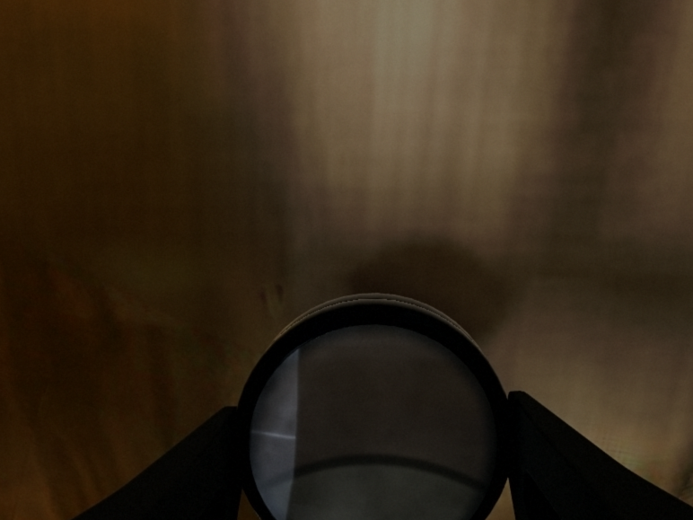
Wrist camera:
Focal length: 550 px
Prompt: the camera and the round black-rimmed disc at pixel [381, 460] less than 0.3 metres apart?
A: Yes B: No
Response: A

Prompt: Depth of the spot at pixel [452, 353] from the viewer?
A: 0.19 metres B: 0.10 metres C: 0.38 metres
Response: B

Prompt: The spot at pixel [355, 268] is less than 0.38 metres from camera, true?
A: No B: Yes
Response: B

